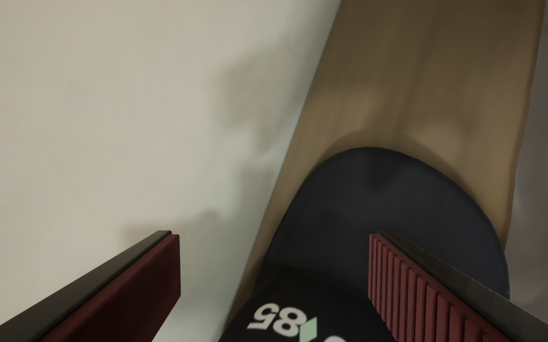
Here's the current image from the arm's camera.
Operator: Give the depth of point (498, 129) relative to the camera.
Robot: 17.7 centimeters from the camera.
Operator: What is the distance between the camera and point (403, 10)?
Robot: Maybe 22.7 centimeters.
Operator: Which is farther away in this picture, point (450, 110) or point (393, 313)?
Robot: Point (450, 110) is further.
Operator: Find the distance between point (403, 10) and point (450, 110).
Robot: approx 9.1 centimeters
